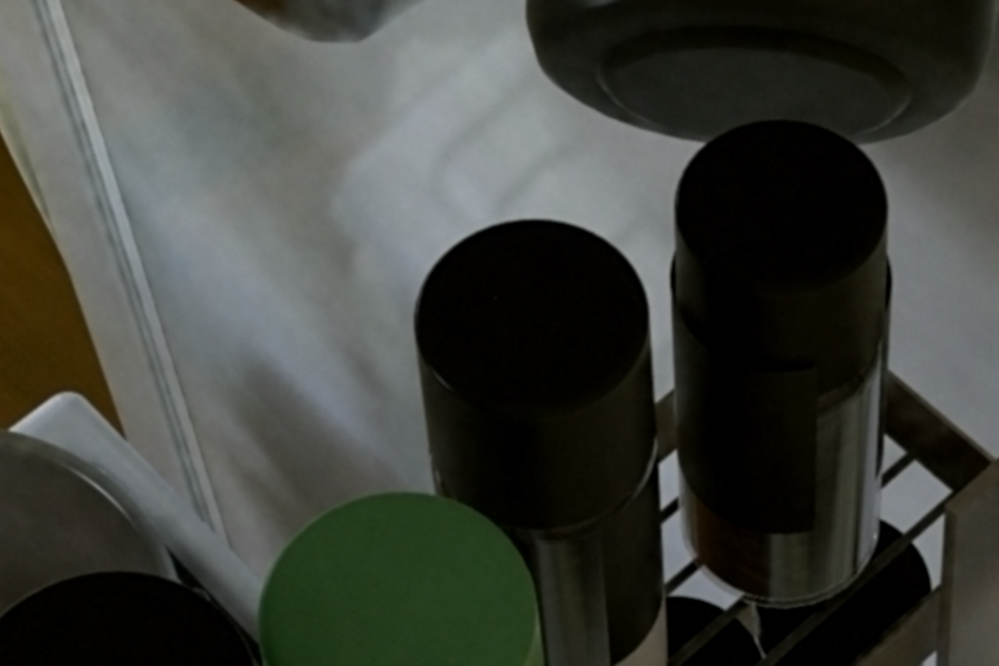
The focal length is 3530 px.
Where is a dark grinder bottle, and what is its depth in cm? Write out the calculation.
Location: (763, 461)
Edges: (672, 363), (888, 363)
Size in the image = 888 - 672 = 216 px
Real size ~ 4.5 cm
Distance = focal length * real size / size in the image = 3530 * 4.5 / 216 = 73.5 cm
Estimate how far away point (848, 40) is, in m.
0.846
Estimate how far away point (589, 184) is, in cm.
123.2
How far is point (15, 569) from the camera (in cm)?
159.1
